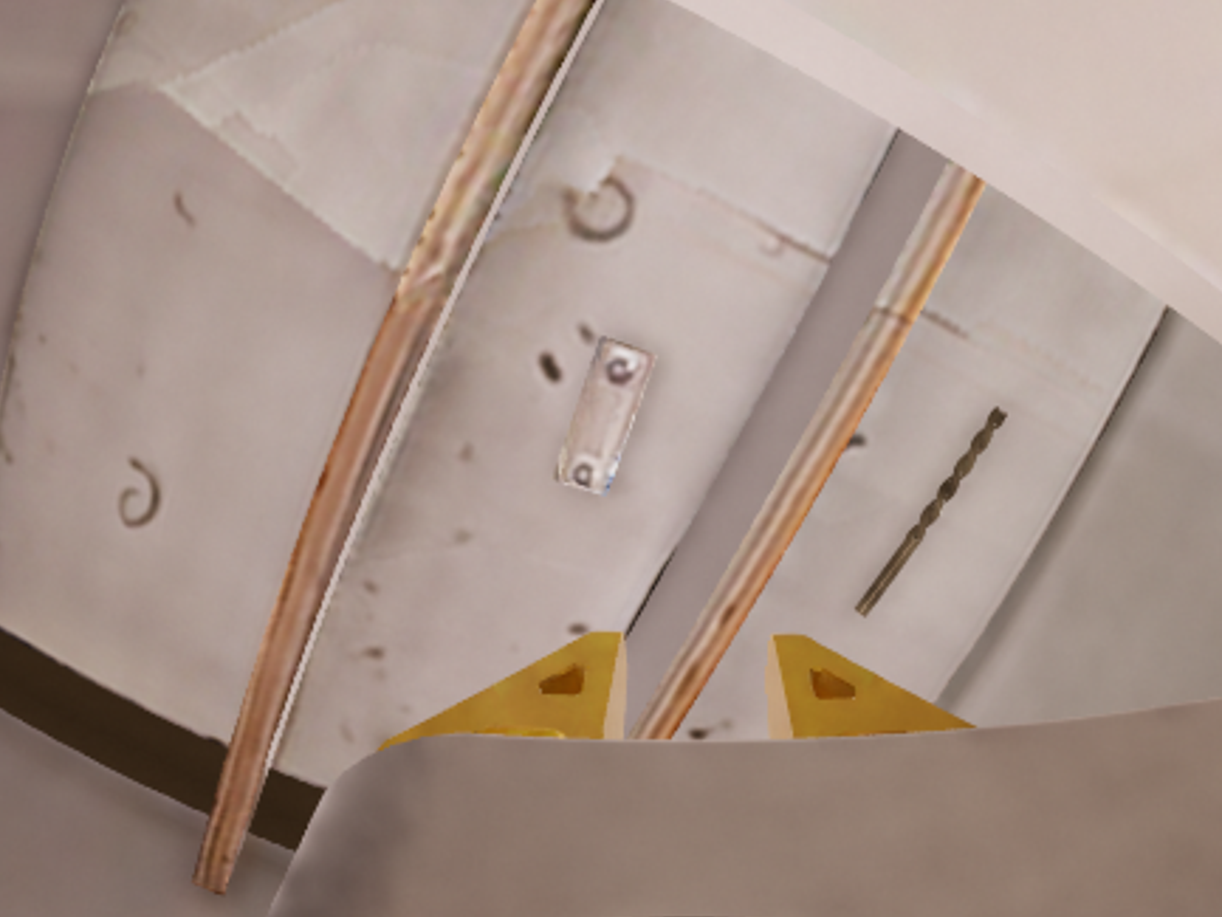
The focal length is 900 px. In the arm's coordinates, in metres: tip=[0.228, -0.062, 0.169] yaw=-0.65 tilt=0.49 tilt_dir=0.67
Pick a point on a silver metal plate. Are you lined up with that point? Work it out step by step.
Silver metal plate: pixel (579, 458)
Where the gripper would land: (626, 380)
Offset right in the picture: about -0.014 m
Offset up in the picture: about -0.023 m
Picture right, in the arm's axes = (cos(yaw), sin(yaw)) = (cos(-0.65), sin(-0.65)) = (0.796, -0.605)
Picture up, in the arm's axes = (-sin(yaw), cos(yaw)) = (0.605, 0.796)
Move = offset right * picture right + offset up * picture up = -0.014 * (0.796, -0.605) + (-0.023) * (0.605, 0.796) = (-0.025, -0.010) m
New position = tip + move = (0.228, -0.062) + (-0.025, -0.010) = (0.203, -0.072) m
Distance to move = sqrt((-0.025)^2 + (-0.010)^2) = 0.027 m
Lined up (within 0.02 m)? 0.027 >= 0.02, so no
